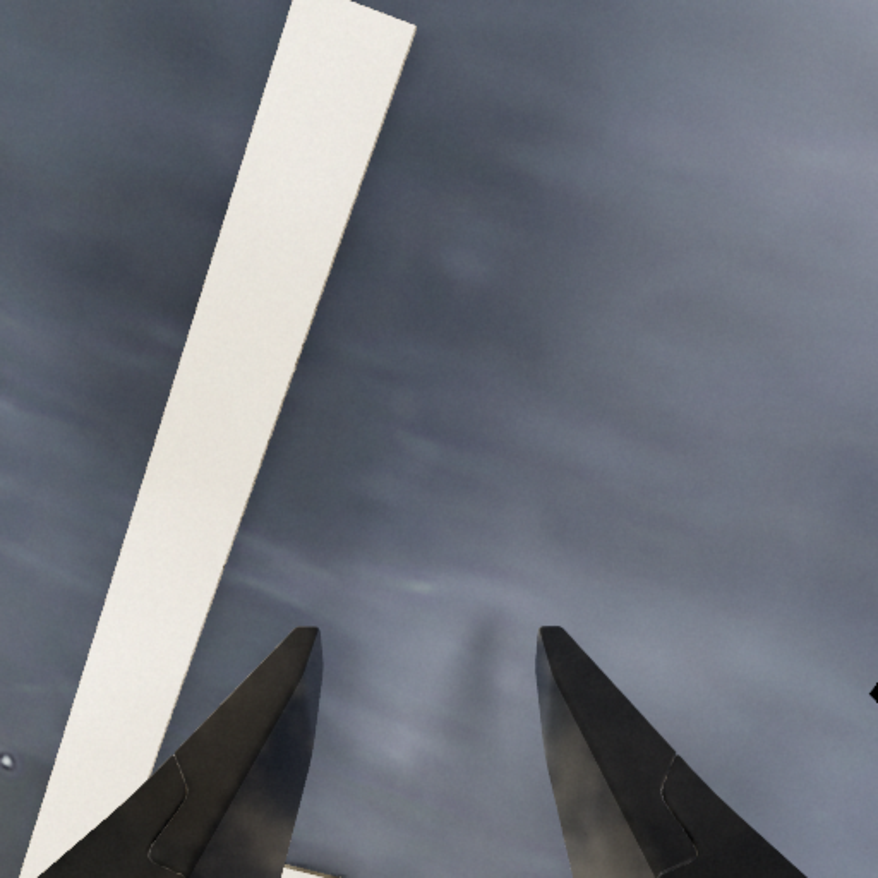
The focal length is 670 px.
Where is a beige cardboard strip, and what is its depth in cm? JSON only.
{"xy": [335, 134], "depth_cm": 14.0}
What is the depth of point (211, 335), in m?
0.153
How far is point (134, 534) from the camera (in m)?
0.167
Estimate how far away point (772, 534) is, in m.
0.137
